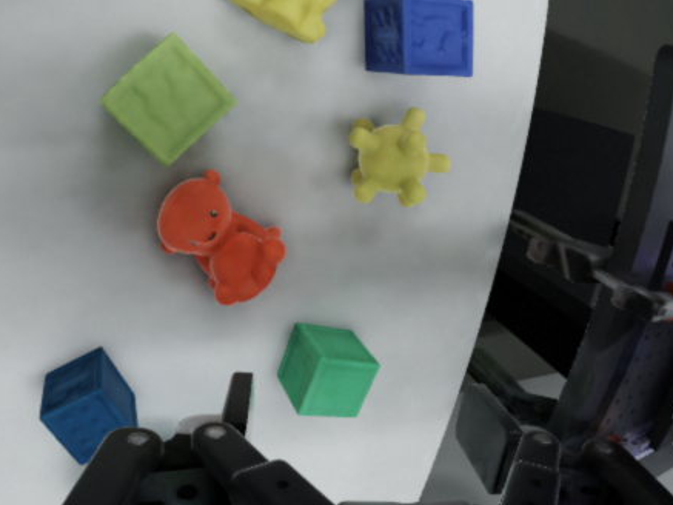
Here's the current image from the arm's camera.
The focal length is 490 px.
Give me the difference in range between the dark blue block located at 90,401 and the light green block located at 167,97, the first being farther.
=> About 4.5 centimeters
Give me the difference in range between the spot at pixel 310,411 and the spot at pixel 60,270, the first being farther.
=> About 6.2 centimeters
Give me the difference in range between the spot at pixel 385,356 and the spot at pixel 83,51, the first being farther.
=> About 18.7 centimeters
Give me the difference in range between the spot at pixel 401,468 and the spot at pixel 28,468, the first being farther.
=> About 18.7 centimeters
